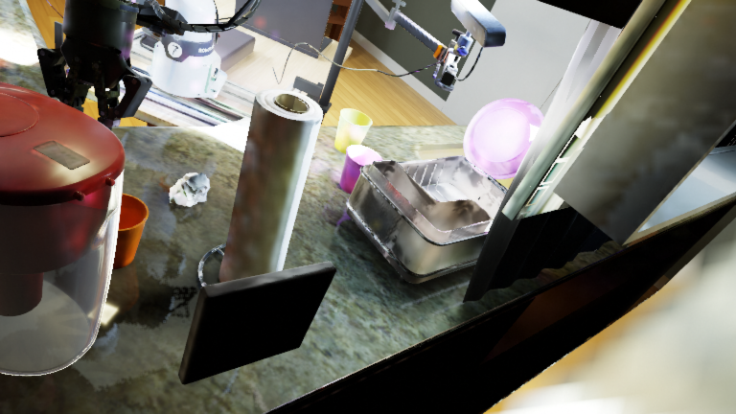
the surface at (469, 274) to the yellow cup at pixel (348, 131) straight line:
42.3 centimetres
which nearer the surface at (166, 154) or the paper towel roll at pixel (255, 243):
The paper towel roll at pixel (255, 243)
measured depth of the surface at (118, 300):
59.1 centimetres
